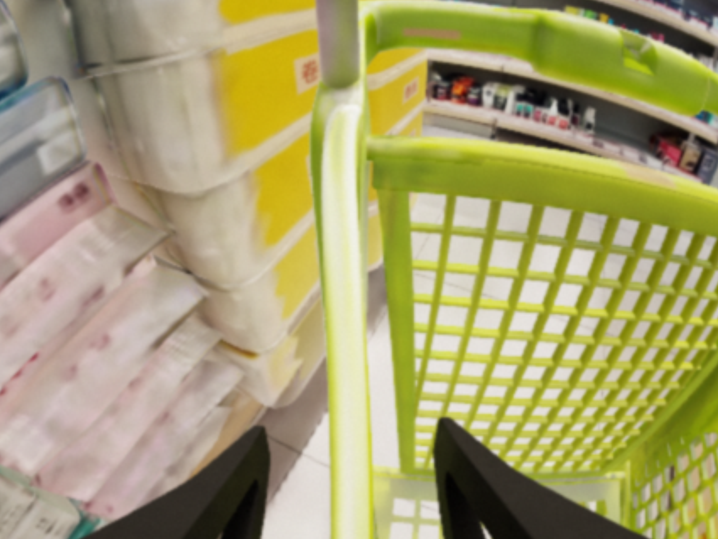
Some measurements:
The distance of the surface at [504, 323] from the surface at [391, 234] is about 9cm.
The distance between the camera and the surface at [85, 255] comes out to 28cm.
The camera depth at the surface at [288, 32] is 32cm.
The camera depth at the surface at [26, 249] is 23cm.
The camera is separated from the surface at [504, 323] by 22cm.
